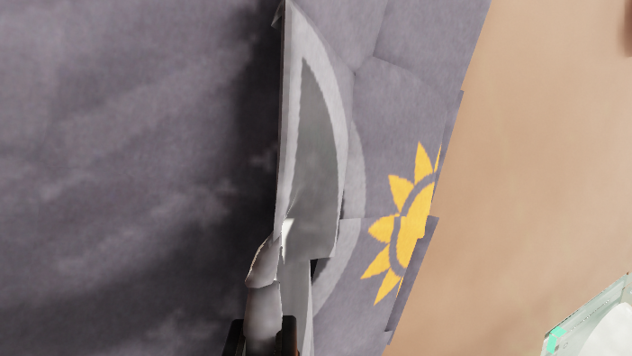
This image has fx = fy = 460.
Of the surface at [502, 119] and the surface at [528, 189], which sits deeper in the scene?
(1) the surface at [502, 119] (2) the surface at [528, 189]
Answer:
2
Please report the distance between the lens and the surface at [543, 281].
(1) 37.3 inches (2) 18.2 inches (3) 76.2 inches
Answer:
2
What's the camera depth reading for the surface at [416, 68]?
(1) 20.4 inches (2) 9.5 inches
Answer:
2
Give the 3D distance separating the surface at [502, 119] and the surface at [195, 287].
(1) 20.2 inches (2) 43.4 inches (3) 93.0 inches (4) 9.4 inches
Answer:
4
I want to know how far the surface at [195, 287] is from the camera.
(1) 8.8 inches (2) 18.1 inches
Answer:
1
